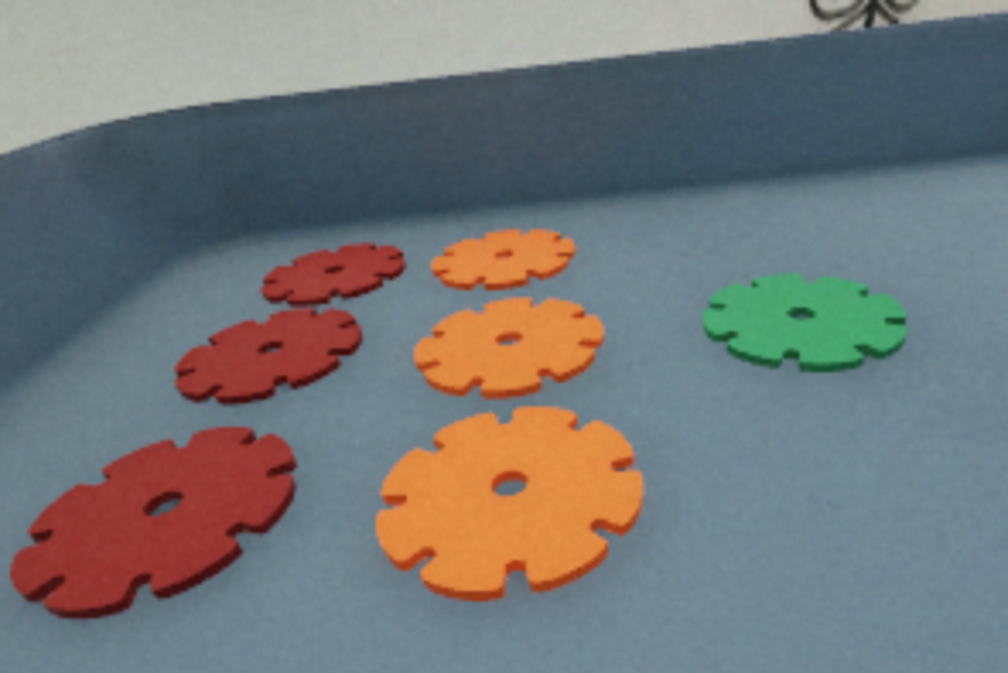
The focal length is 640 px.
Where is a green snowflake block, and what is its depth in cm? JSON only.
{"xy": [879, 333], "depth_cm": 10.2}
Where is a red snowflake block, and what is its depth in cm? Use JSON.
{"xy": [312, 271], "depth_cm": 15.2}
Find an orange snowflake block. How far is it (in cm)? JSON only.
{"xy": [473, 565], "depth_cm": 7.0}
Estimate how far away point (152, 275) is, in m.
0.160
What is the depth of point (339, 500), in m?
0.084
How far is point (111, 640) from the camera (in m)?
0.068
